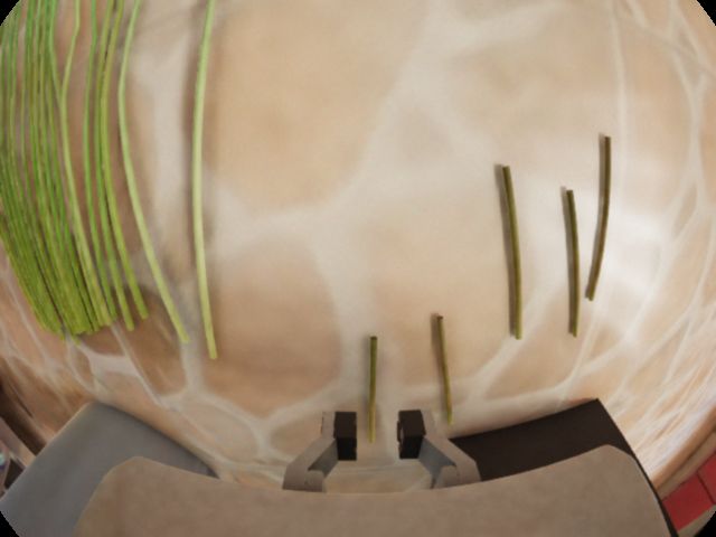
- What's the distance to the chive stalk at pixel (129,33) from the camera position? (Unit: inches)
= 2.9
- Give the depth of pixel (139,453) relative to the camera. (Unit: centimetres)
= 15.6
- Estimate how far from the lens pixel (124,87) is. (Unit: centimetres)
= 8.7
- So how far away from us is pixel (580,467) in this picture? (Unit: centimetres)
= 6.8
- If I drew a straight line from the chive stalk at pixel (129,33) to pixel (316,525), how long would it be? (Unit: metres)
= 0.199
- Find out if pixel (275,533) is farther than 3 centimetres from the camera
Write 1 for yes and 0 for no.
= 1
